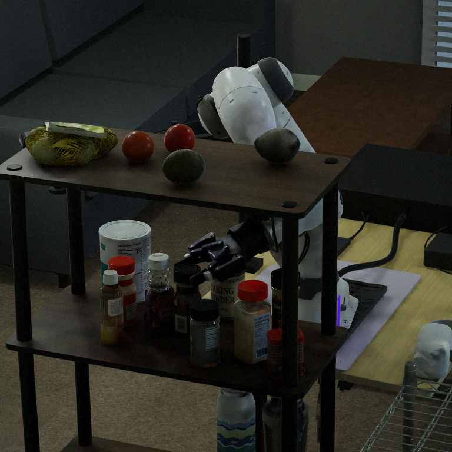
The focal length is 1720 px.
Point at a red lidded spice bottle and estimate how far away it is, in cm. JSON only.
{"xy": [254, 321], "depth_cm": 314.3}
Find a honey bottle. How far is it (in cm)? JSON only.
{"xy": [158, 315], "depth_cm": 329.5}
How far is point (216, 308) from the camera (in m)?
3.132
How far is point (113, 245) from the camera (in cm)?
338.0
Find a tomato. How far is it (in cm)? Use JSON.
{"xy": [132, 148], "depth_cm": 314.3}
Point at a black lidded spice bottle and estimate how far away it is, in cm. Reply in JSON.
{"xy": [206, 354], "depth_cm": 315.5}
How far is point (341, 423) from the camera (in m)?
5.061
